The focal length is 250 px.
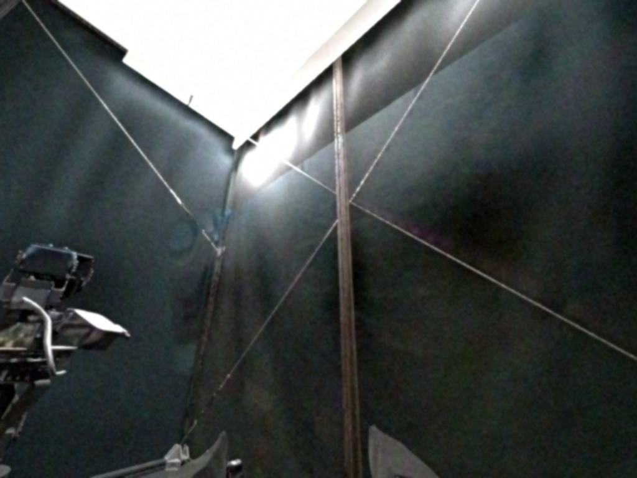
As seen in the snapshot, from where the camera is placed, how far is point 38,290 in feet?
1.006

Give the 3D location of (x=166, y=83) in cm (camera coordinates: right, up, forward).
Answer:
(-59.3, 60.5, 96.1)

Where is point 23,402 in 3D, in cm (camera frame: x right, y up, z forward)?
(-36.0, -19.9, 30.1)

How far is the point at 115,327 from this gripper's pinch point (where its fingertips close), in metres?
0.357

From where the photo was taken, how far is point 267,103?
1.030 metres

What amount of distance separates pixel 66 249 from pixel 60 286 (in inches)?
12.81

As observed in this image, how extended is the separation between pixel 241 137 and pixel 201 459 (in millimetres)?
1200

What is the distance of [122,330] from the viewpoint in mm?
345

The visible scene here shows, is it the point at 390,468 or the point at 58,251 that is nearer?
the point at 390,468

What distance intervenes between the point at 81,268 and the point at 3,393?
174 mm

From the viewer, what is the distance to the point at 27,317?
30.6 cm

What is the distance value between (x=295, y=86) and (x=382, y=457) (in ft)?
3.392

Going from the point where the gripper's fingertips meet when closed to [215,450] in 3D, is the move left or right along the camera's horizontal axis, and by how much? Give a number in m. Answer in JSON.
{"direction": "left", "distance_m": 0.027}

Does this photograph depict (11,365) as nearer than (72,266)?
Yes

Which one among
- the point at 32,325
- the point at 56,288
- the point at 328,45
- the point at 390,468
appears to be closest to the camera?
the point at 390,468

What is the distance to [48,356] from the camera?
0.764 ft

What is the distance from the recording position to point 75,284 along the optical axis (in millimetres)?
364

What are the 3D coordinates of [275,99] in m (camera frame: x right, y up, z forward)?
(-0.169, 0.553, 0.980)

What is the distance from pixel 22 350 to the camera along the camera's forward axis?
285mm

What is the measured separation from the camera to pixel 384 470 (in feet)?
0.238

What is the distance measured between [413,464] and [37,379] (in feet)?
1.548

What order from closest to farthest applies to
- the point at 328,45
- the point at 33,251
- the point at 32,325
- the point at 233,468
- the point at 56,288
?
the point at 233,468, the point at 32,325, the point at 33,251, the point at 56,288, the point at 328,45

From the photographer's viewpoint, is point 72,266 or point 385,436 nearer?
point 385,436

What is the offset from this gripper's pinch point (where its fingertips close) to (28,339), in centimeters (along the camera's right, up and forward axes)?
(-33.7, -4.1, 19.9)

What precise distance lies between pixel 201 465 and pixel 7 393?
0.448 metres

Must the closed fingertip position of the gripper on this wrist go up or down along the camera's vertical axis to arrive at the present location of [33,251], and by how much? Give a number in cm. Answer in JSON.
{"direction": "up", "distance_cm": 6.1}

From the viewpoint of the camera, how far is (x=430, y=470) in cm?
6.7
